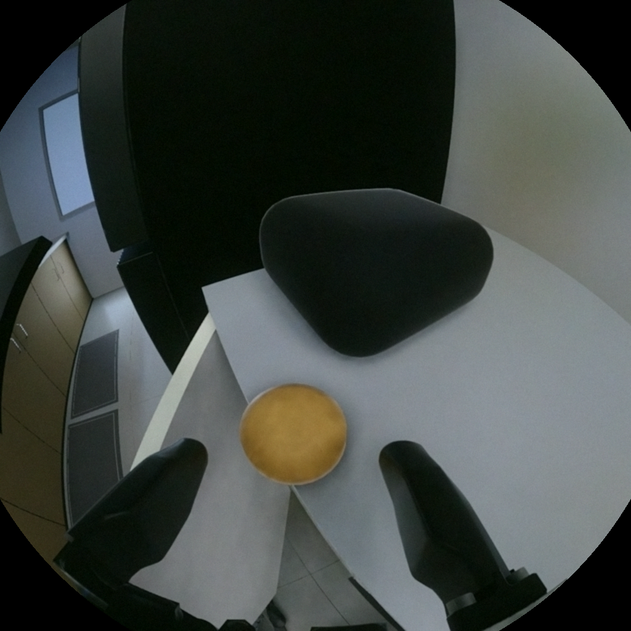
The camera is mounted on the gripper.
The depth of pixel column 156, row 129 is 182mm.
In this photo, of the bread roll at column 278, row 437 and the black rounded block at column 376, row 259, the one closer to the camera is the bread roll.
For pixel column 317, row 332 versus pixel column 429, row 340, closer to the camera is pixel column 317, row 332.
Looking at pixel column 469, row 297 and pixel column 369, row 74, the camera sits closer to pixel column 469, row 297.
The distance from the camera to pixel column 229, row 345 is 191mm.
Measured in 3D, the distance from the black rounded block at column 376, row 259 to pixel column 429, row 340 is 107mm.
